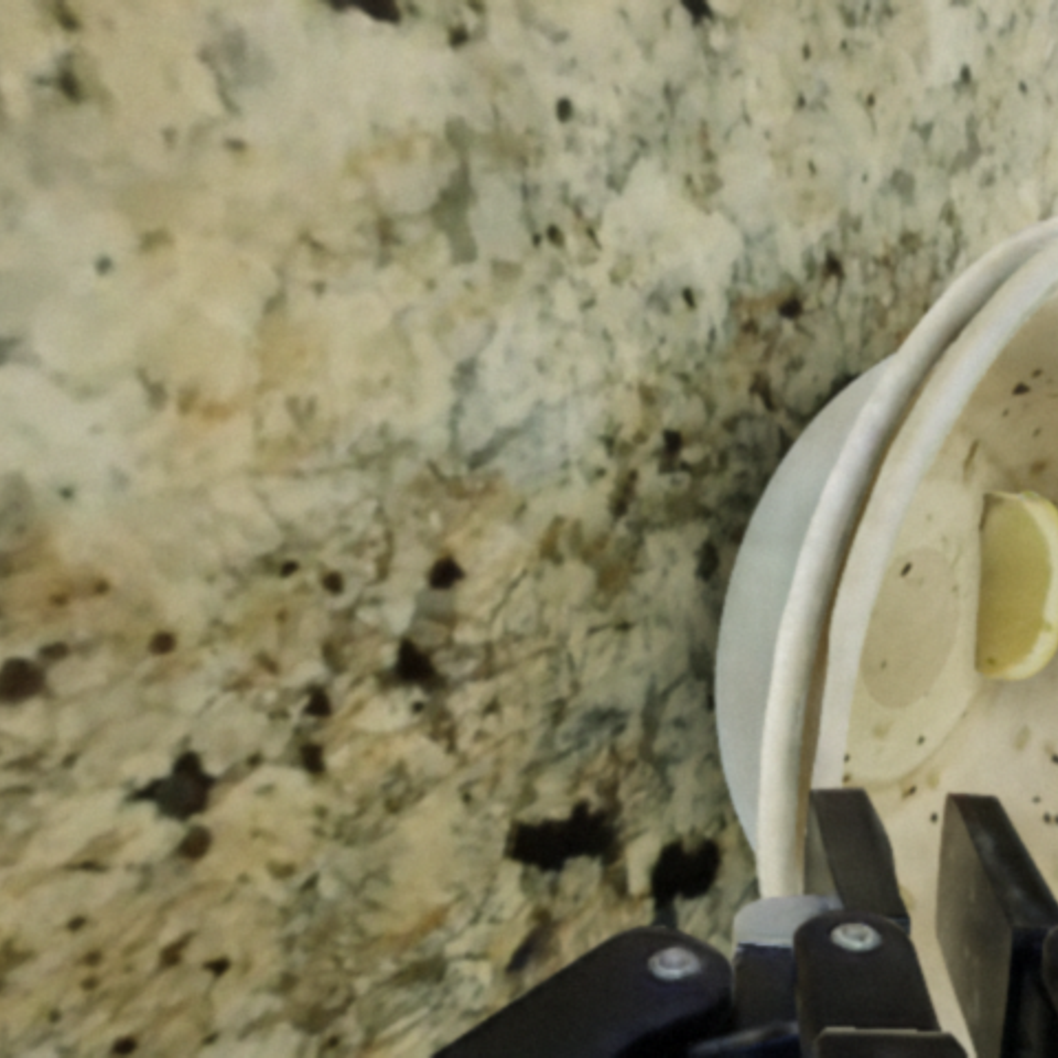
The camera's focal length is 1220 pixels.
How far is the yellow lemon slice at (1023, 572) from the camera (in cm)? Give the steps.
True size ≈ 5.4 cm
Edges: (1020, 678), (1027, 489)
Size in pixels = √((1027 - 1020)² + (678 - 489)²) = 189 px
Depth = focal length × true size / size in pixels = 1220 × 5.4 / 189 = 34.9 cm
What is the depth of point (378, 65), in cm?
20.5
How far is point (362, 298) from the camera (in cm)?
21.0
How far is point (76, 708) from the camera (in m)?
0.189
